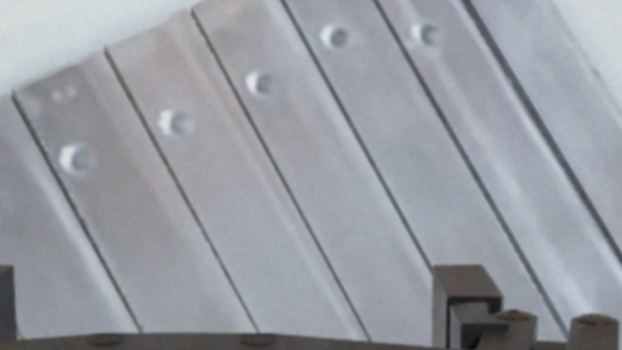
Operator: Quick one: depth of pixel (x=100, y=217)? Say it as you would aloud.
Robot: Three hundred ninety-one millimetres
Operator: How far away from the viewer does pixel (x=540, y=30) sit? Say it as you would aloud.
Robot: Four hundred thirty-nine millimetres
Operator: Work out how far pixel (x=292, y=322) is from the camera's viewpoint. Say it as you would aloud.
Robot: Three hundred ninety-two millimetres
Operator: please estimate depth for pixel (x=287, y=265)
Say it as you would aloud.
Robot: Three hundred ninety-seven millimetres
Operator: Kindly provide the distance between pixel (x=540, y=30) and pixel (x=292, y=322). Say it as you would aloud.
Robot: One hundred thirty-nine millimetres
